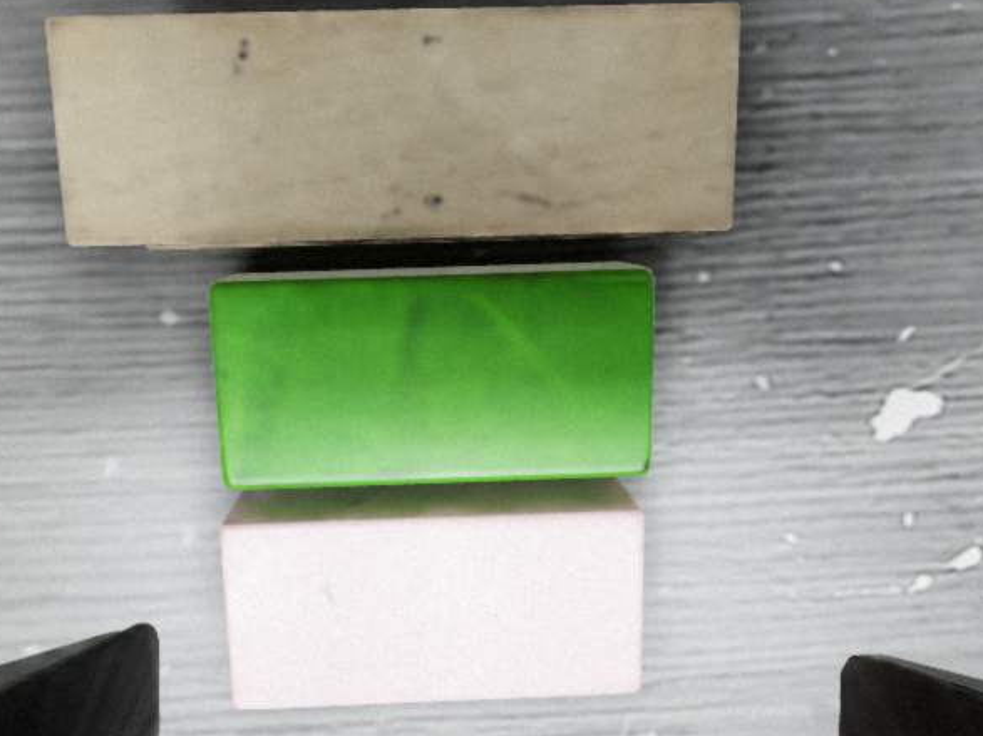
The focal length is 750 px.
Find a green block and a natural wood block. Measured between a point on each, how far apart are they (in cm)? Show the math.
Green block: at (541, 343), depth ≈ 10.1 cm
Natural wood block: at (660, 117), depth ≈ 8.3 cm
Gap in the image plane ≈ 2.8 cm
Depth gap = 10.1 − 8.3 = 1.8 cm
Straight-line distance = √(gap in the image plane² + depth gap²) = √(2.8² + 1.8²) = 3.3 cm
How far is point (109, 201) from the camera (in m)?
0.083
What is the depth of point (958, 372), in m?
0.119
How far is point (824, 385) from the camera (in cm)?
11.9
